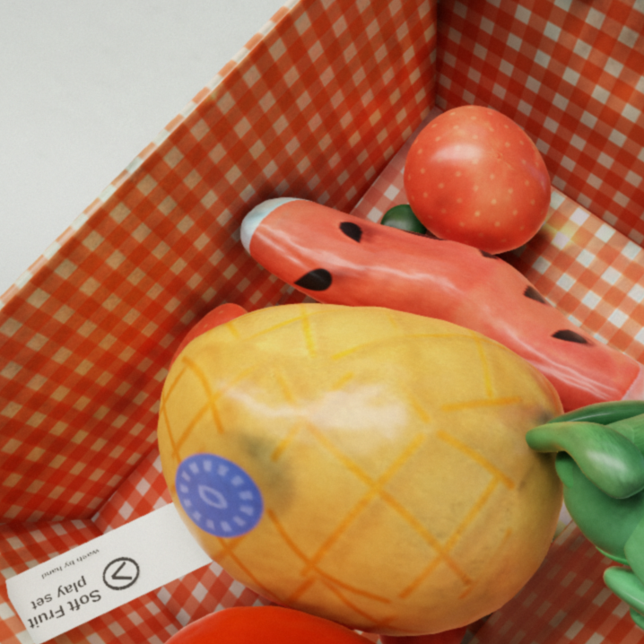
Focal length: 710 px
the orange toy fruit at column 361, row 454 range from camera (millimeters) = 139
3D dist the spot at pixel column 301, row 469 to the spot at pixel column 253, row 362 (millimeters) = 26
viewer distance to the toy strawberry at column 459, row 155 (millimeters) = 217
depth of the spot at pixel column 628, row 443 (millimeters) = 123
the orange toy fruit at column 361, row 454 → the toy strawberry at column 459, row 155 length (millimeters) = 115
